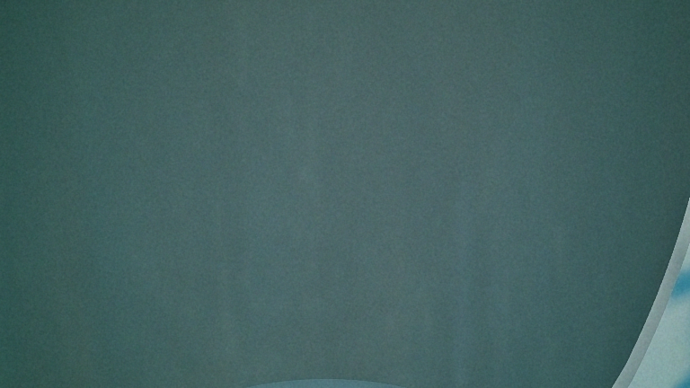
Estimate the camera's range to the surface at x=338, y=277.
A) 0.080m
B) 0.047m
A) 0.080m
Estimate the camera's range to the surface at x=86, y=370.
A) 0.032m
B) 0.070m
B) 0.070m
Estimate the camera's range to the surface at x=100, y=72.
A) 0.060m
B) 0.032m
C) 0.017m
A) 0.060m
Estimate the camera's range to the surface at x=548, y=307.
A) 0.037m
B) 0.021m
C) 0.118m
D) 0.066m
D) 0.066m
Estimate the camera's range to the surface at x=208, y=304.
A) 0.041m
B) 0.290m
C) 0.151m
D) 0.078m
D) 0.078m
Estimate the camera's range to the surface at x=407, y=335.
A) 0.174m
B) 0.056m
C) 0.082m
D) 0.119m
C) 0.082m
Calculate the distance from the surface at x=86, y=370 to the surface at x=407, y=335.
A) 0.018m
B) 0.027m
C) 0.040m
C) 0.040m
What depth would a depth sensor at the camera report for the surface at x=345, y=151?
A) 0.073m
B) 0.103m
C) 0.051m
A) 0.073m
